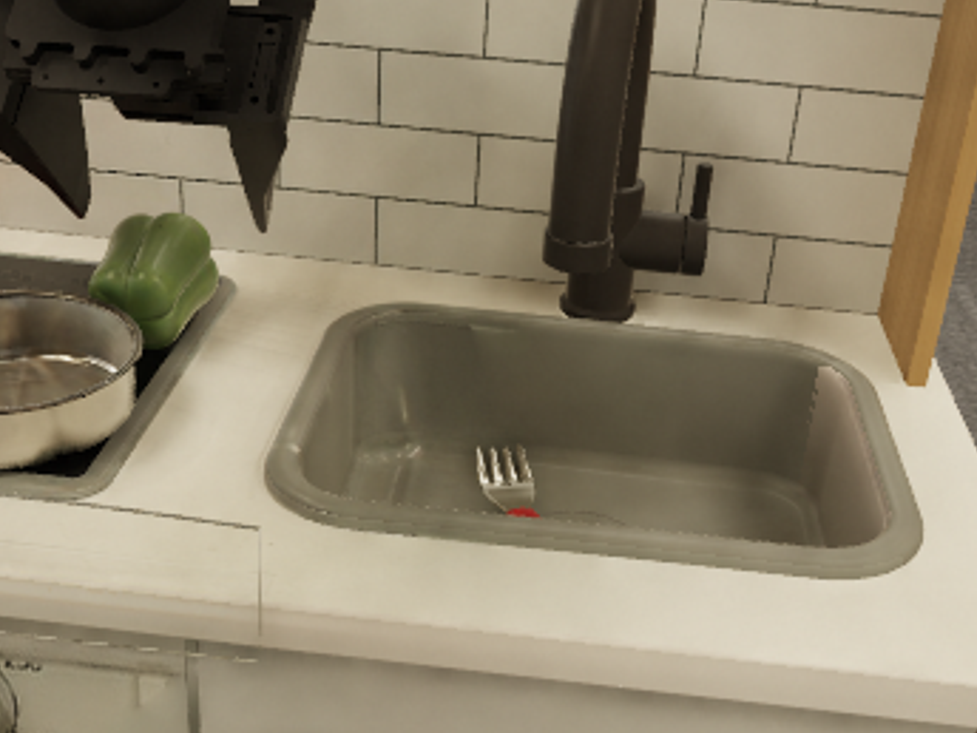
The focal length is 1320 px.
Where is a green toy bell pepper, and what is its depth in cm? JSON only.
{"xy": [183, 274], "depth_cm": 55.2}
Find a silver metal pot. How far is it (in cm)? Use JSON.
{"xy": [75, 356], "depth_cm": 54.1}
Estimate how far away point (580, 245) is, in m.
0.487
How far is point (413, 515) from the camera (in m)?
0.459
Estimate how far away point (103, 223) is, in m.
0.672
